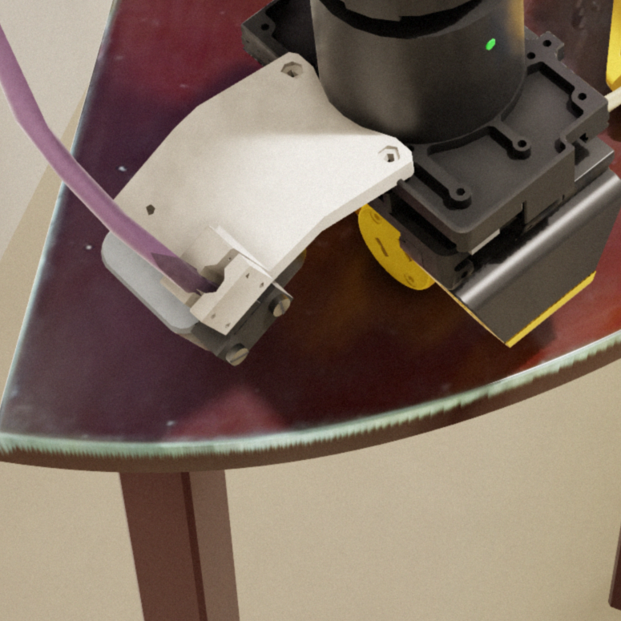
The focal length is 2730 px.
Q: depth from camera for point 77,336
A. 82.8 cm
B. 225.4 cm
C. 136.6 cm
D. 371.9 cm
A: A. 82.8 cm
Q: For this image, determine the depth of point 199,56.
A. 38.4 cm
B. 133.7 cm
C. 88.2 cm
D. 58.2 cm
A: C. 88.2 cm
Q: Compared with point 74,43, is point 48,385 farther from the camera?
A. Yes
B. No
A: B. No
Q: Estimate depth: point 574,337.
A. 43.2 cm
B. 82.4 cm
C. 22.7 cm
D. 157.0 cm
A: B. 82.4 cm
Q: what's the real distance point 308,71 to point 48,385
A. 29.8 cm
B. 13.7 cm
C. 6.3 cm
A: B. 13.7 cm
